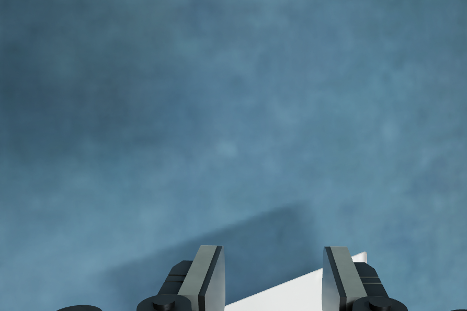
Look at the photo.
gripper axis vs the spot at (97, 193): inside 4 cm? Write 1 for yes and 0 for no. 0
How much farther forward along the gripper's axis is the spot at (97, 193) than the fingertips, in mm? Around 90 mm.
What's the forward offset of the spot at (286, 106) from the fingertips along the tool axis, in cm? Around 11.9 cm.
